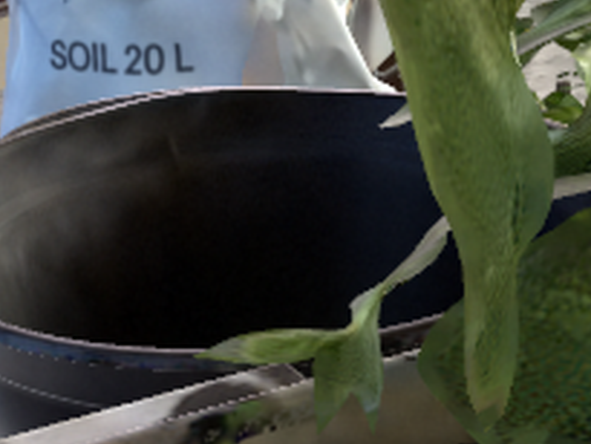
Pixel (384, 76) sits deeper in the scene than pixel (50, 373), by 1025 mm.
From where the picture was taken, pixel (292, 185) is about 314 mm away.
Pixel (462, 237) sits 131 mm from the camera.
Of pixel (148, 73) and pixel (125, 119), the one with the larger depth is pixel (148, 73).
The image puts pixel (428, 309) at a depth of 308 mm.
The vector from pixel (125, 119) to pixel (50, 373) has a length of 117 mm.
